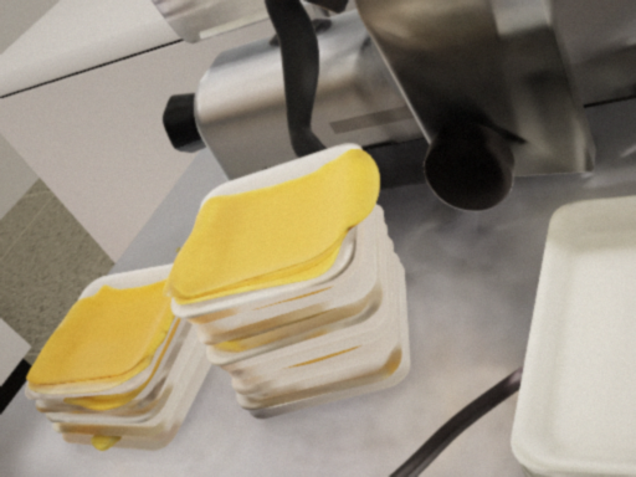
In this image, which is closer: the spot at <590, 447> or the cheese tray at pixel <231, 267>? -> It's the spot at <590, 447>.
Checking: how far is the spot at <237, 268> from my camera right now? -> Maybe 46 cm.
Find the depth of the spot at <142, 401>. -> The spot at <142, 401> sits about 52 cm away.
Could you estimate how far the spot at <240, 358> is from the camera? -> Maybe 46 cm.
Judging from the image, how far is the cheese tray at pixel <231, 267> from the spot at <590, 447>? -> Close to 24 cm.
